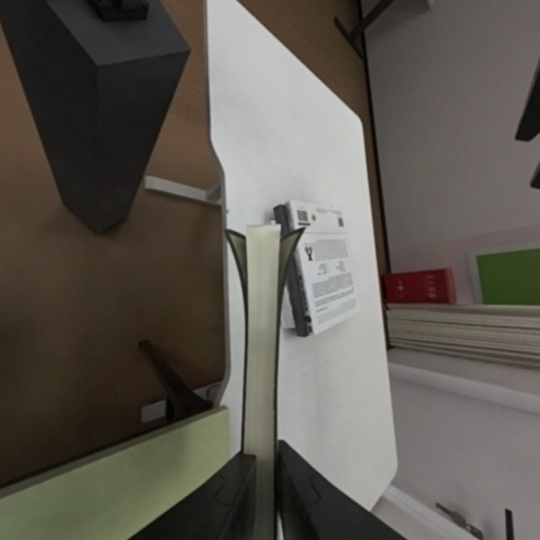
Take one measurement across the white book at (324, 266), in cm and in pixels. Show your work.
Physical size ≈ 25.3 cm
Opposite edges: (313, 203), (335, 324)
Size in pixels = √((335 − 313)² + (324 − 203)²) = 123 px
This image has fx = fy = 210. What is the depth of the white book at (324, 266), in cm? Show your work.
Distance from the camera = focal length × physical size ÷ size in pixels = 210 × 25.3 ÷ 123 = 43.2 cm
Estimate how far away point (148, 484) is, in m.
0.242
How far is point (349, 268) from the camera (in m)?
0.495
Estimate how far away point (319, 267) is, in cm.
42.1
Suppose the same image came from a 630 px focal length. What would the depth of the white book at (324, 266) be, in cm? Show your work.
Distance from the camera = focal length × physical size ÷ size in pixels = 630 × 25.3 ÷ 123 = 129.6 cm
